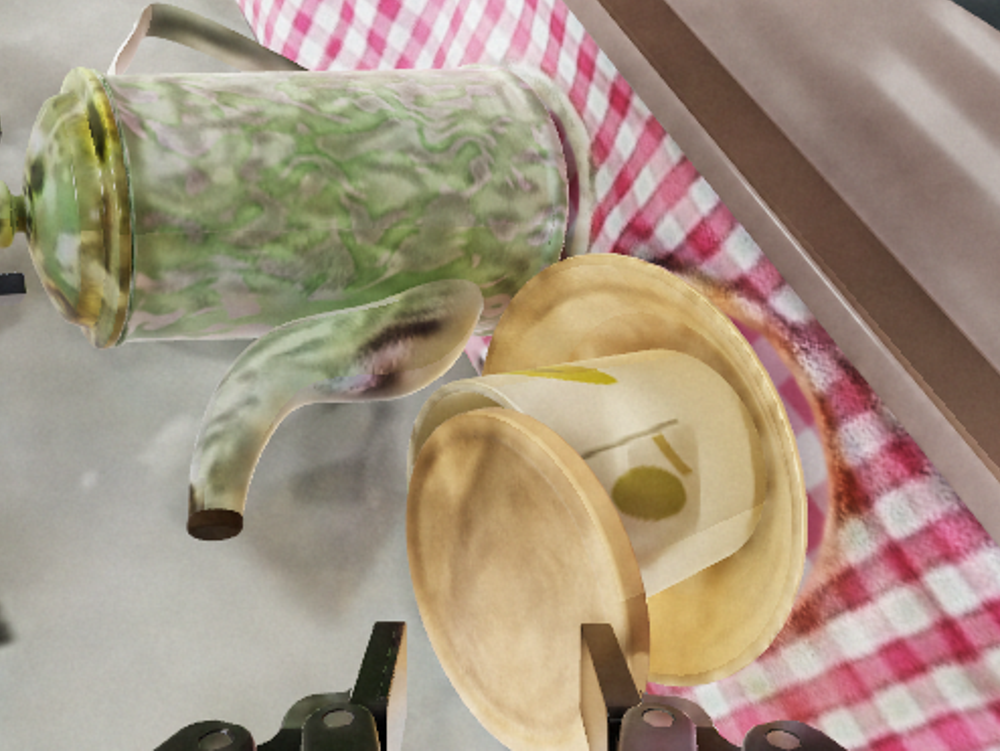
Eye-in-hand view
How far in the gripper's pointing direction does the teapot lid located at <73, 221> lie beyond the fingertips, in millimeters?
70
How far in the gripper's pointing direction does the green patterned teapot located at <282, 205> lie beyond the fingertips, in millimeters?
94
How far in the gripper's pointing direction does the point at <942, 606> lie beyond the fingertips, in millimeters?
57
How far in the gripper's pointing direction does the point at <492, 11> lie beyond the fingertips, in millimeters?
207
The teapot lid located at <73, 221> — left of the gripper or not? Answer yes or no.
yes
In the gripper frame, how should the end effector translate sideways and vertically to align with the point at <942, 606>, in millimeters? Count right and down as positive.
133, 11
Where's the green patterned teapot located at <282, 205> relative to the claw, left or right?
left
